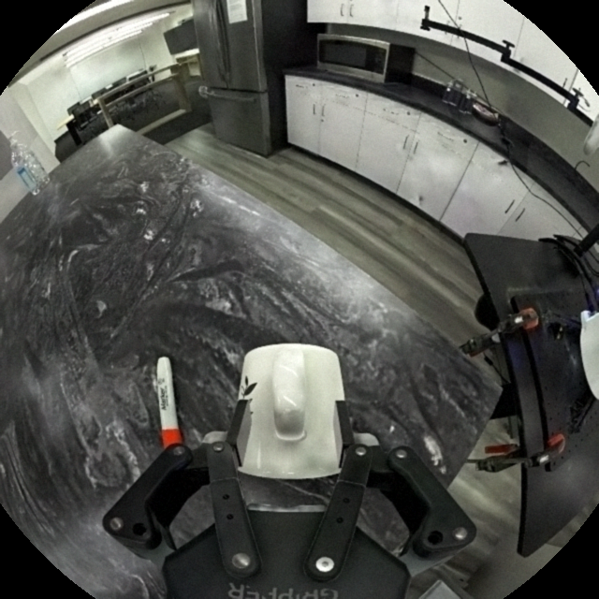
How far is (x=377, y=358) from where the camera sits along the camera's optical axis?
27.7cm

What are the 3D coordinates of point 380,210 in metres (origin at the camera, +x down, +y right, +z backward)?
(-0.690, 0.625, -1.775)

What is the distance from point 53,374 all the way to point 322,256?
1.568 feet

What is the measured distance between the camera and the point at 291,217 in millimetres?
1724

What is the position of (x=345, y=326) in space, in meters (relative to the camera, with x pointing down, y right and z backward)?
(0.032, 0.056, -0.297)

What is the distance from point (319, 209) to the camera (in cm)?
176.7

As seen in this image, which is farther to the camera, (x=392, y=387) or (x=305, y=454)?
(x=392, y=387)

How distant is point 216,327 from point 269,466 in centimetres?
19.2

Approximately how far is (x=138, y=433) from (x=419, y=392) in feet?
1.12

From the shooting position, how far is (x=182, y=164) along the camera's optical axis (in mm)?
485

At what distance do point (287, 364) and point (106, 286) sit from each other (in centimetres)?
37.0

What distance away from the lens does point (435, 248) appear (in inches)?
63.15

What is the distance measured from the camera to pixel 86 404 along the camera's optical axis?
0.24m

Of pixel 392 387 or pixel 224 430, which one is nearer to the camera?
pixel 224 430

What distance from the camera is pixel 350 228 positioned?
1.67 m

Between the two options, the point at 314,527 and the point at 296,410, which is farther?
the point at 296,410

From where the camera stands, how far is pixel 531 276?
13.51 inches
